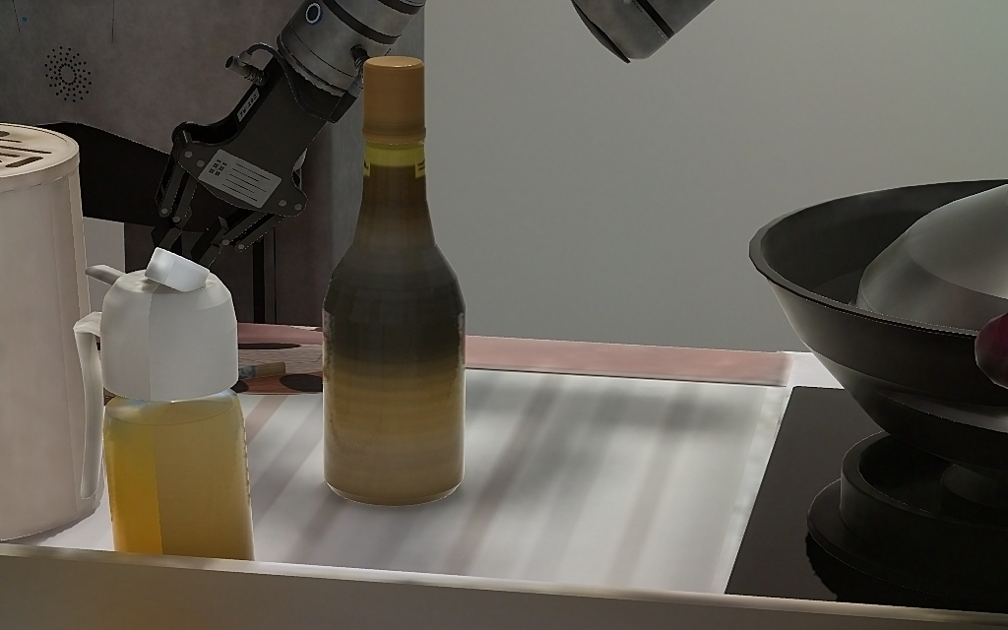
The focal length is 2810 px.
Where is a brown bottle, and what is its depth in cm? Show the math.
Location: (399, 283)
Edges: (394, 56), (394, 505)
Apparent size = 505 − 56 = 449 px
Actual size ≈ 24.8 cm
Depth = focal length × actual size / apparent size = 2810 × 24.8 / 449 = 155.2 cm
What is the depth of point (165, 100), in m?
1.929
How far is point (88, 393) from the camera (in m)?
1.395
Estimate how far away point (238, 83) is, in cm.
192.3
